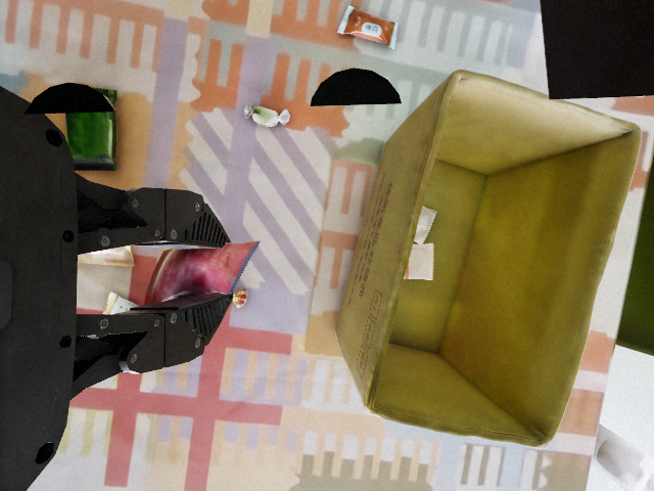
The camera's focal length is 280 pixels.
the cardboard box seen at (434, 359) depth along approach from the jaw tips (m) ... 0.139
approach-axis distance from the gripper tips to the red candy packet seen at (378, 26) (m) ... 0.102
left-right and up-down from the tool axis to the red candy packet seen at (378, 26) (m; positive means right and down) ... (0.132, -0.267)
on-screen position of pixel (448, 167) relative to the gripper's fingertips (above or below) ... above
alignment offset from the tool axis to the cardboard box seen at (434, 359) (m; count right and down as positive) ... (0.197, 0.105)
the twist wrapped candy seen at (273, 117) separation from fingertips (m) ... 0.193
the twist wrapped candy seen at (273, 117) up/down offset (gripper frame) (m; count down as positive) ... -0.165
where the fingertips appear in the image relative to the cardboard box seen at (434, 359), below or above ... above
